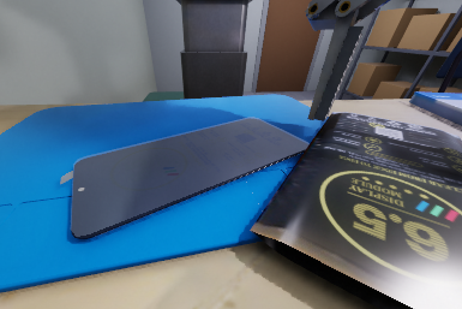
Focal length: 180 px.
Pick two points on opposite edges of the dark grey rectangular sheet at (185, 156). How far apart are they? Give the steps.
Actual span: about 14.8 cm
Endpoints: (72, 201), (270, 123)
Span in pixels = sqrt((270 - 72)^2 + (201 - 123)^2) = 213 px
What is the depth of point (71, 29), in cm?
110.1
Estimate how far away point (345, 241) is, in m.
0.065
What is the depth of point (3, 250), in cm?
7.2
